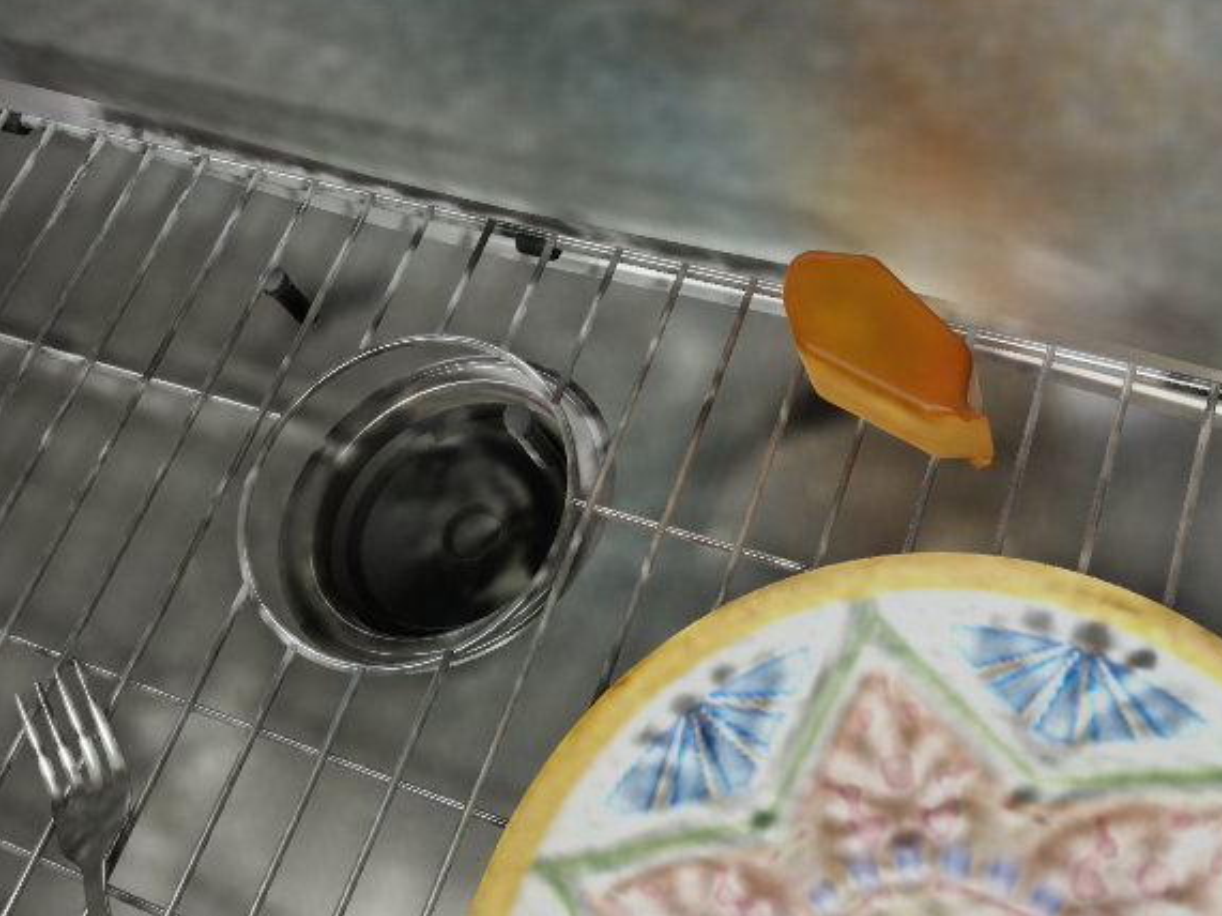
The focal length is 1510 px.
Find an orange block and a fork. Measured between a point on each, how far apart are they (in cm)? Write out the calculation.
Orange block: at (880, 352), depth ≈ 44.9 cm
Fork: at (99, 816), depth ≈ 46.8 cm
Difference across the image ≈ 28.1 cm
Depth difference = 46.8 − 44.9 = 1.9 cm
Straight-line distance = √(difference across the image² + depth difference²) = √(28.1² + 1.9²) = 28.2 cm
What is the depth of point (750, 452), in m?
0.528
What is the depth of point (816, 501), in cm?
51.4
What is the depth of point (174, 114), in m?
0.632
